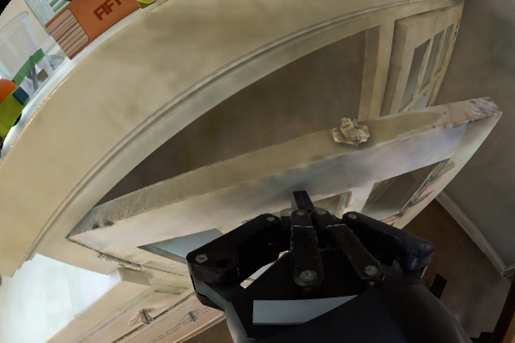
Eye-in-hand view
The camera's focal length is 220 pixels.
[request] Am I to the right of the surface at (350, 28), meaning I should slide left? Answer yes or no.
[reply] no
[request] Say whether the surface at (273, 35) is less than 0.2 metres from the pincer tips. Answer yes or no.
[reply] yes
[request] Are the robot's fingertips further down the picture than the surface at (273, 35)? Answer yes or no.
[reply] yes
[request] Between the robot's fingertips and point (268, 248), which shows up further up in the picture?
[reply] the robot's fingertips
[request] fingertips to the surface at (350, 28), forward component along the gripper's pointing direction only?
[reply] 0.096 metres
